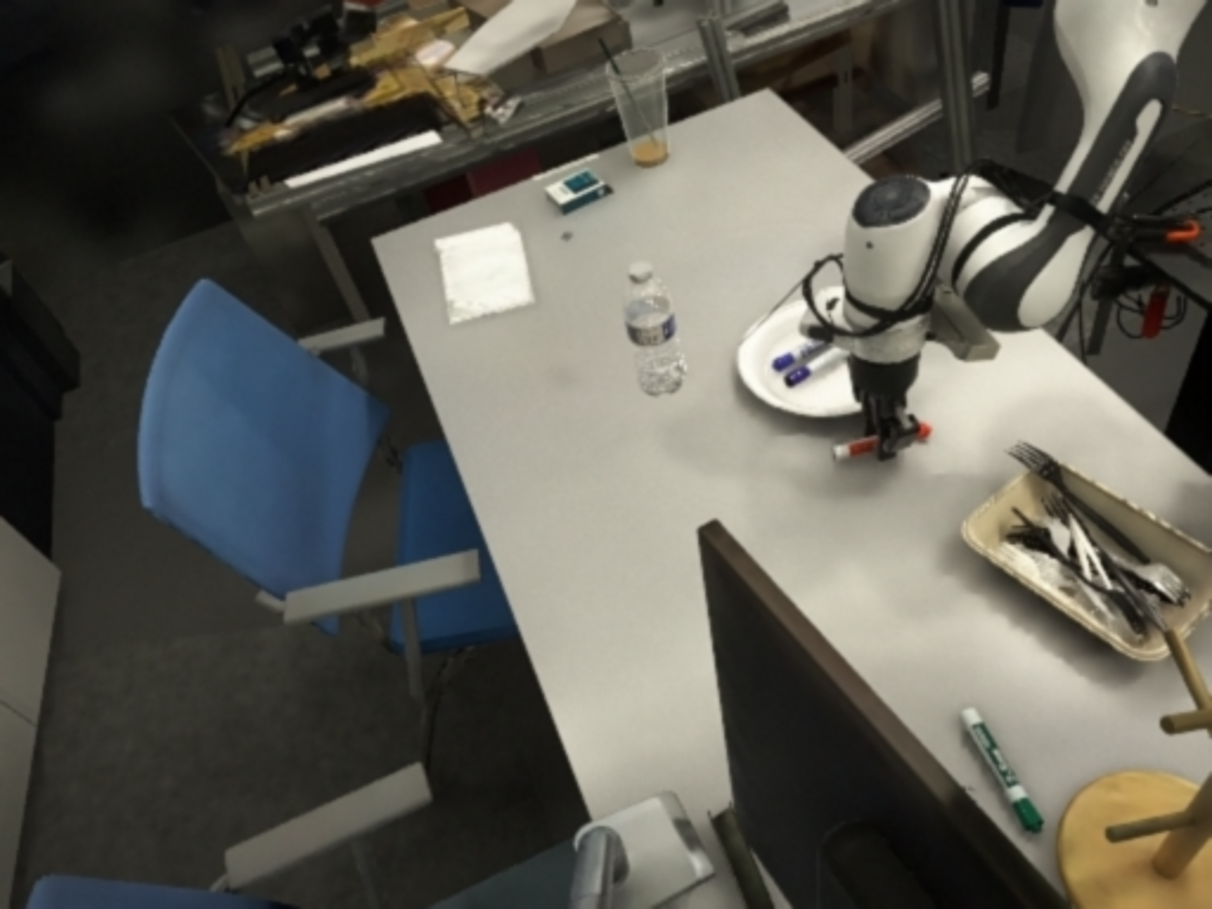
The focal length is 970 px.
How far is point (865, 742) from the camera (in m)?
0.42
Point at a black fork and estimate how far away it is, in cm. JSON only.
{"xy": [1047, 472], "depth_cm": 104.6}
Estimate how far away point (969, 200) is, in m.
0.93
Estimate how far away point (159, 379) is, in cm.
128.7
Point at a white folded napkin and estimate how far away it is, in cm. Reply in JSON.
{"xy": [500, 268], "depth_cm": 154.2}
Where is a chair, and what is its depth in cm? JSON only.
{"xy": [299, 429], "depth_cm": 151.1}
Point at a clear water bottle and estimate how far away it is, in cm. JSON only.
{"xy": [649, 356], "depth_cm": 123.8}
